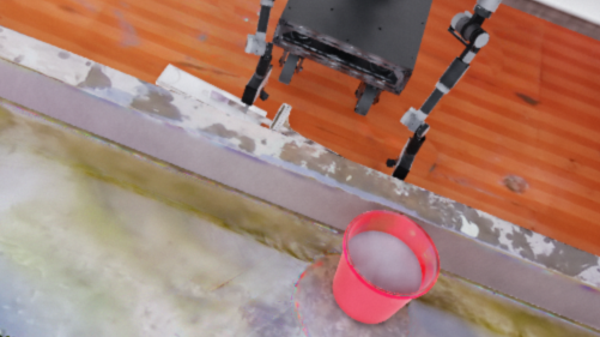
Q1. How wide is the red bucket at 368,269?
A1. Roughly 0.4 m.

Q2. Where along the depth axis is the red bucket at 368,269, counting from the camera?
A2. The red bucket at 368,269 sits about 2.7 m away.

